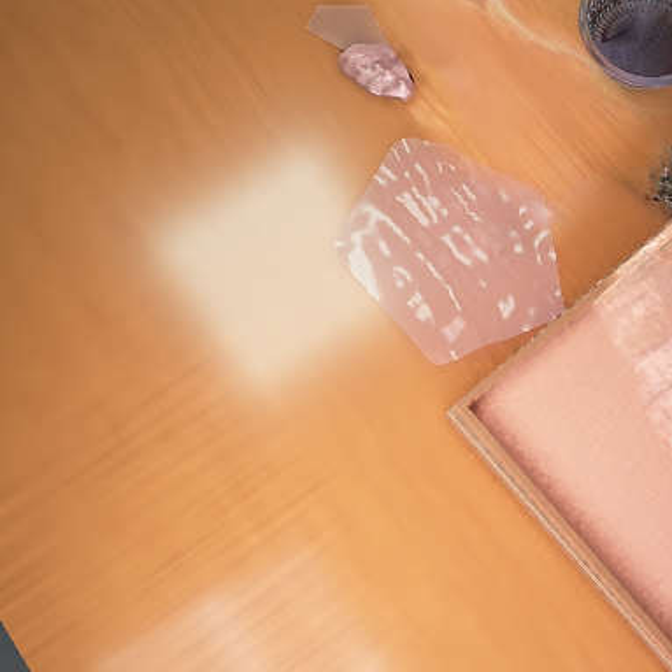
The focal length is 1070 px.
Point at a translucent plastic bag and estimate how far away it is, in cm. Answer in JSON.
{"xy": [500, 278], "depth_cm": 132.3}
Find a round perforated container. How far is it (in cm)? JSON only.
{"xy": [653, 60], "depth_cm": 141.5}
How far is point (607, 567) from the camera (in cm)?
118.2
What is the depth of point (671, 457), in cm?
121.6
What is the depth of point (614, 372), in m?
1.24
